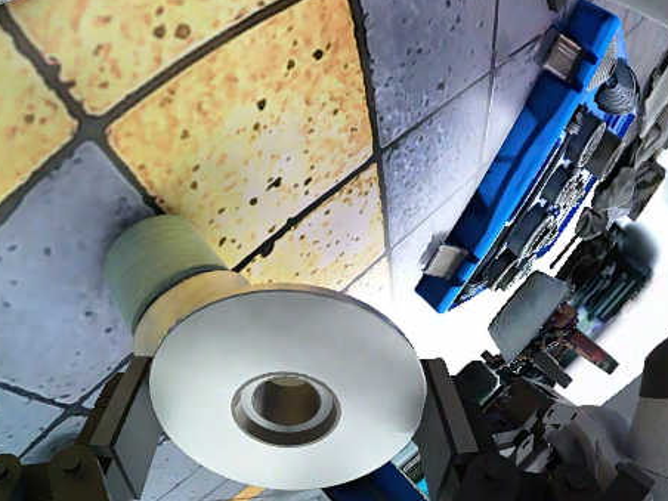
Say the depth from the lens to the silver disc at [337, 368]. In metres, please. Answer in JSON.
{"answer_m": 0.100}
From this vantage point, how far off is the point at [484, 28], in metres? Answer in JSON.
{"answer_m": 0.311}
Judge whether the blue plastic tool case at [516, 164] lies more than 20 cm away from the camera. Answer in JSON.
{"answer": true}
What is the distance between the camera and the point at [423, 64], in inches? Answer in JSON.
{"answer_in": 11.5}
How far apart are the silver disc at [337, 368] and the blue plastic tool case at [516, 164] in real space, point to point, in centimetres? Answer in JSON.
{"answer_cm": 46.6}
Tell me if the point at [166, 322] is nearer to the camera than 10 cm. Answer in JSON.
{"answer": false}
